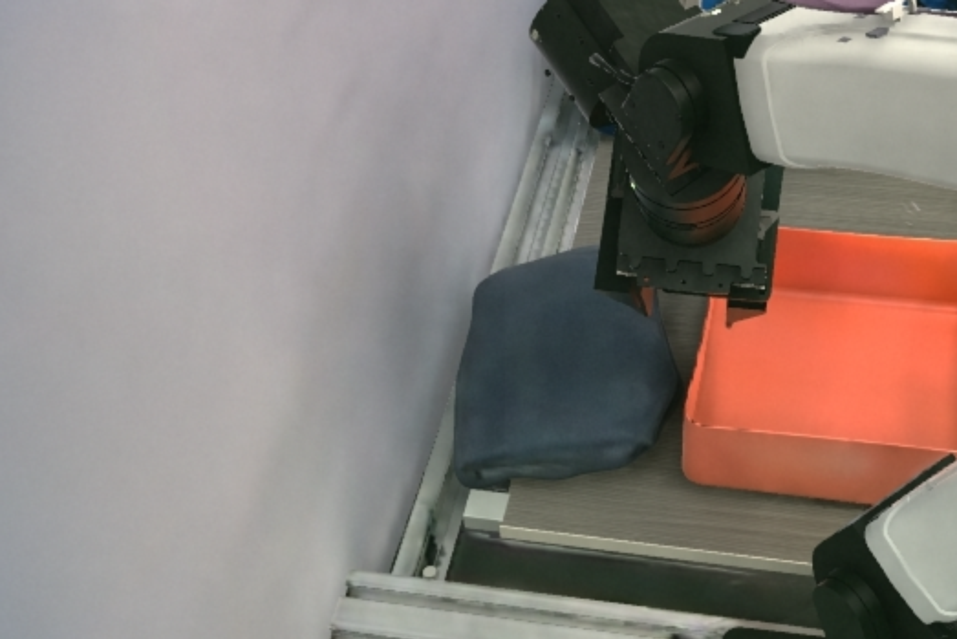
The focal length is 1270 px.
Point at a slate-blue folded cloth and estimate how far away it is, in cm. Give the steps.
Location: (551, 346)
Opposite edges: (455, 385), (670, 344)
Size in the image = √((670 - 455)² + (385 - 344)²) = 219 px
True size ≈ 14.4 cm
Distance from the camera = focal length · true size / size in the image = 1270 · 14.4 / 219 = 83.5 cm
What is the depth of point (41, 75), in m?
0.391
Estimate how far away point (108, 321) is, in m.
0.446
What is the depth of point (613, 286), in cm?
70.6
